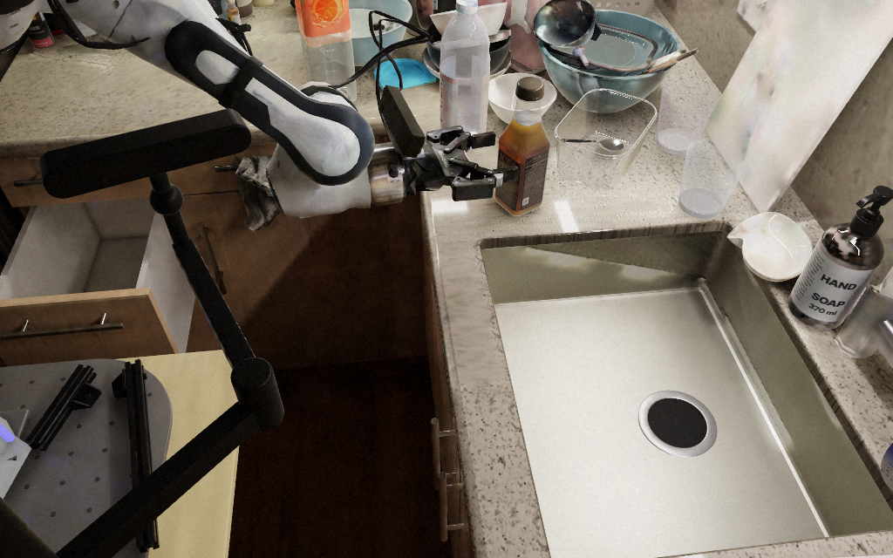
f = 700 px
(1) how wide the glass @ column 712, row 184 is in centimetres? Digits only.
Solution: 8.2
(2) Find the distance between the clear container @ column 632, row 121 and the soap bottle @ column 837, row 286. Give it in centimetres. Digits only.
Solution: 46.9
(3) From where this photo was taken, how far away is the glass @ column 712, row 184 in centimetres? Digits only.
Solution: 104.5
